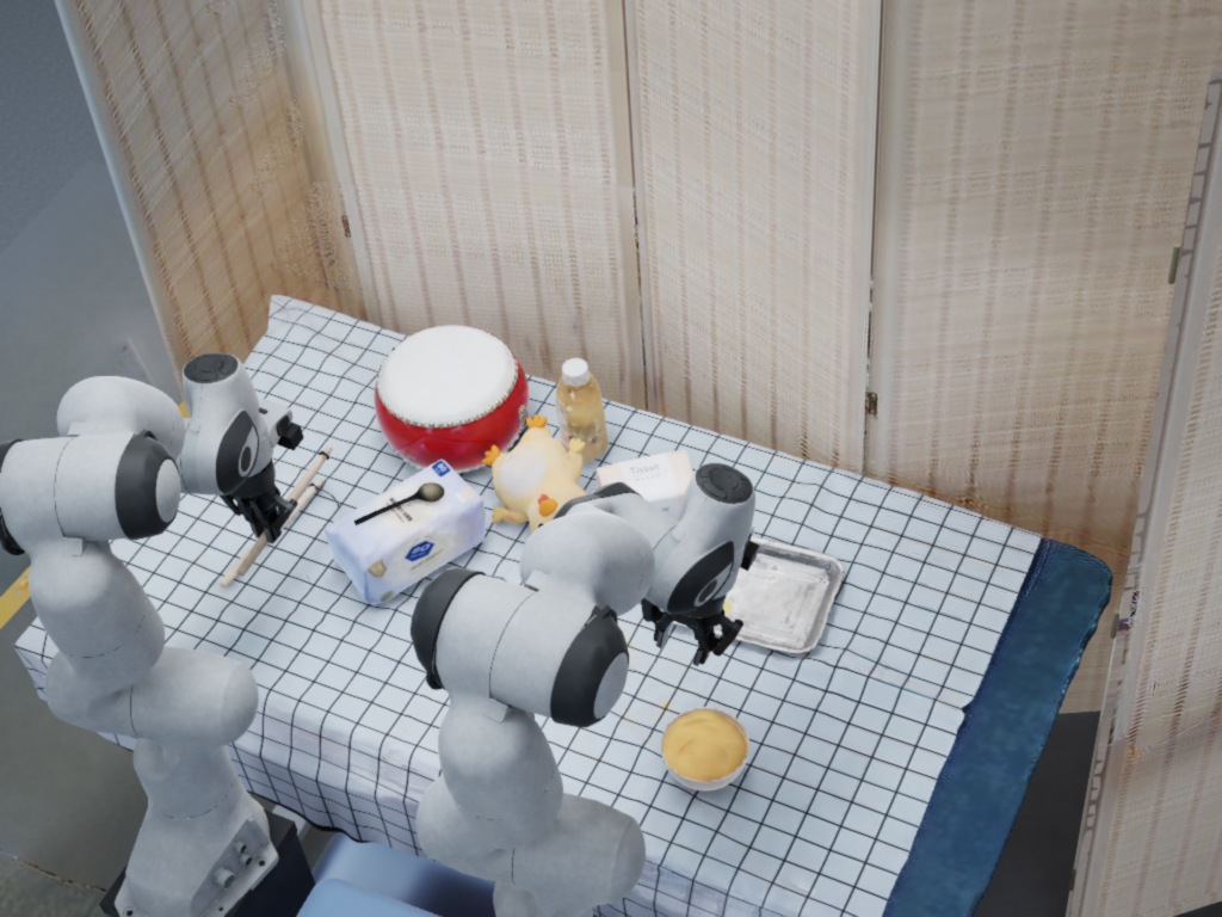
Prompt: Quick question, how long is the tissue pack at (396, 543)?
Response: about 0.22 metres

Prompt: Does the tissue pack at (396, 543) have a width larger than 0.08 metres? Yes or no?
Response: yes

